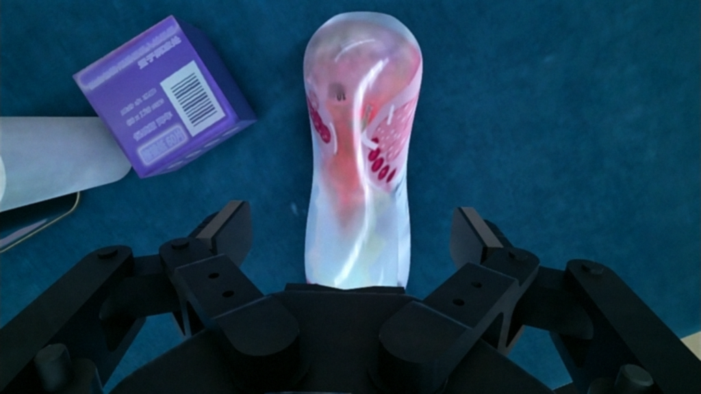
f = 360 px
Question: What is the distance that the fingertips are from the purple box at x=181, y=111, in centimetres? Digits only.
Answer: 12.3

Question: What is the distance that the fingertips are from the surface at x=282, y=213, in centimetres? Digits only.
Answer: 11.7

Question: What is the distance that the fingertips are from the surface at x=267, y=47, in centimetres? Digits only.
Answer: 14.7

Question: What is the distance that the fingertips are from the surface at x=485, y=8, in centimetres? Digits only.
Answer: 17.3

